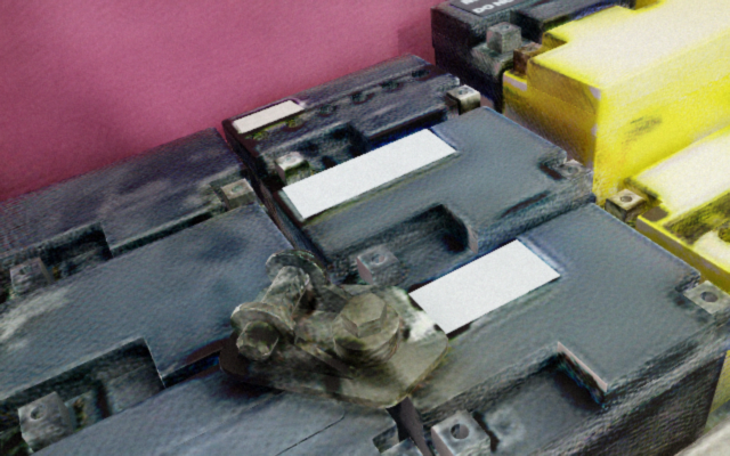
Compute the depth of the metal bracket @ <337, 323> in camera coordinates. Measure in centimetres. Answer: 18.7 cm or so.
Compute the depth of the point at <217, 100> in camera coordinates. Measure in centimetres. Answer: 33.8 cm or so.
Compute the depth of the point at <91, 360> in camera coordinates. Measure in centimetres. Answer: 20.3 cm or so.
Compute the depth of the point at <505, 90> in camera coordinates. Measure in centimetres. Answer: 29.7 cm or so.
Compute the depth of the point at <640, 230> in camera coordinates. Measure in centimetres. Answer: 26.0 cm or so.
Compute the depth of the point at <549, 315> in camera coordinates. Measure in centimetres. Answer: 20.4 cm or so.
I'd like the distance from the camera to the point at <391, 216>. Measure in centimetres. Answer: Looks like 24.1 cm.
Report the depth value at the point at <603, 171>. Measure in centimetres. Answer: It's roughly 27.5 cm from the lens.
